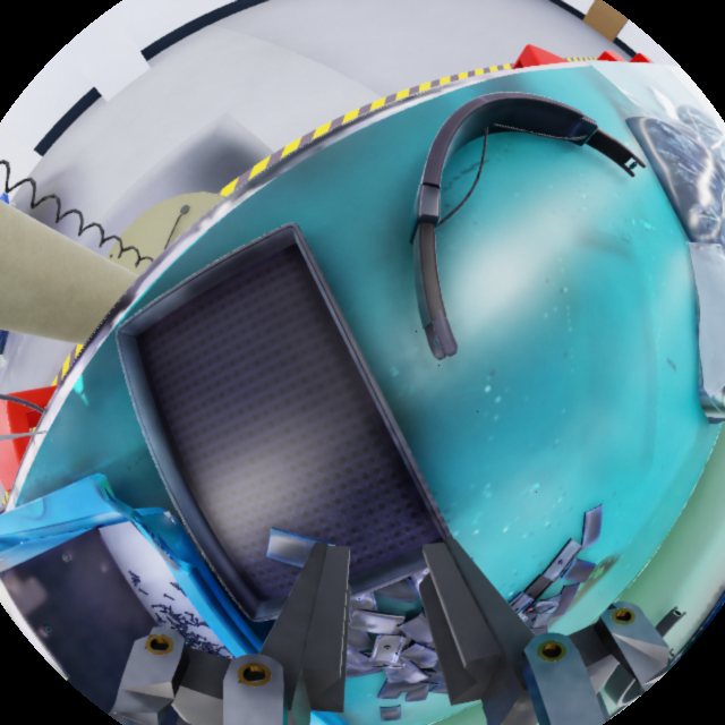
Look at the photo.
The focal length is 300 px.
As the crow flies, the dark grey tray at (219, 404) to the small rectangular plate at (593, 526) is 8.4 inches.
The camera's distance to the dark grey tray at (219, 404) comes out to 4.5 inches.
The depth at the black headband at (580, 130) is 5.0 inches.
